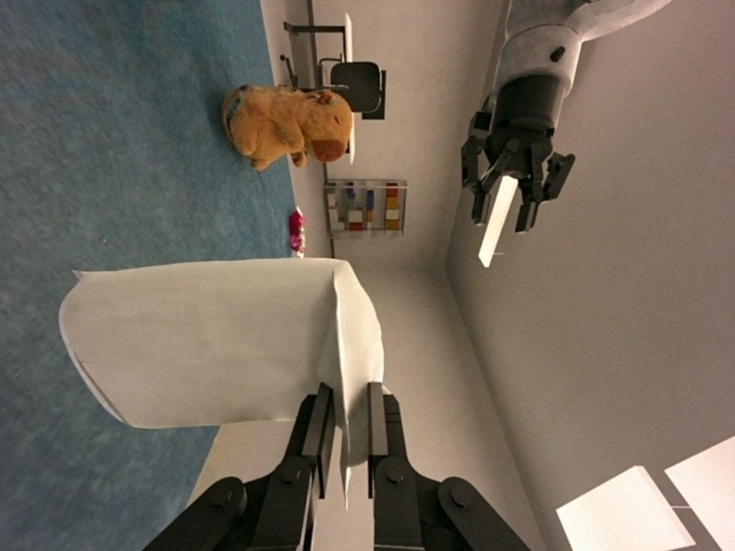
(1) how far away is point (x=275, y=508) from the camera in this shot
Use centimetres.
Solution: 7.3
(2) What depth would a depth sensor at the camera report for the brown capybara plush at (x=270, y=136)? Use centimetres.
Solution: 47.0
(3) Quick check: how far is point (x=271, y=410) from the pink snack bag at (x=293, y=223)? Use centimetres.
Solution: 77.4
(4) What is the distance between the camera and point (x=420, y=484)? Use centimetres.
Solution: 8.3
